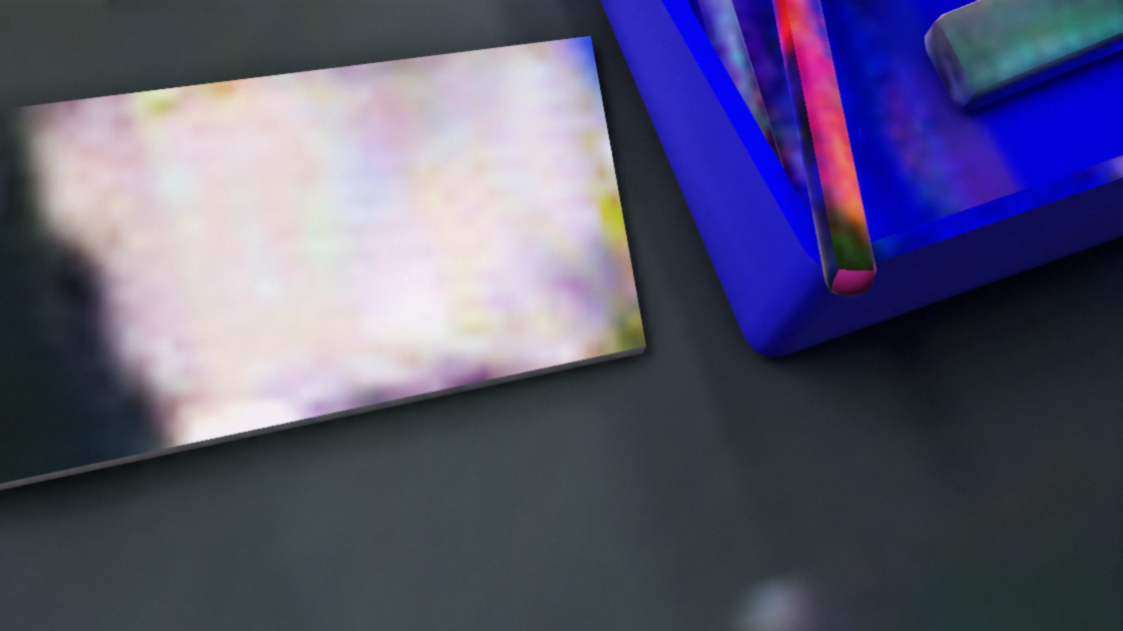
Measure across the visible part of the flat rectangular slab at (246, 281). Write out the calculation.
Real size ≈ 6.0 cm
Endpoints: (211, 83), (273, 431)
Size in the image = √((273 - 211)² + (431 - 83)²) = 353 px
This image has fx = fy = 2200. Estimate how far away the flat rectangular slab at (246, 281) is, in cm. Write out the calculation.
Distance = focal length · real size / size in the image = 2200 · 6.0 / 353 = 37.4 cm
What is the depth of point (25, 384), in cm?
34.8
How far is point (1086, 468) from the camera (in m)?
0.361
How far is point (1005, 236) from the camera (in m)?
0.330
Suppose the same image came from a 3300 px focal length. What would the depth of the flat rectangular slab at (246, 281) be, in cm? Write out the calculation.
Distance = focal length · real size / size in the image = 3300 · 6.0 / 353 = 56.1 cm
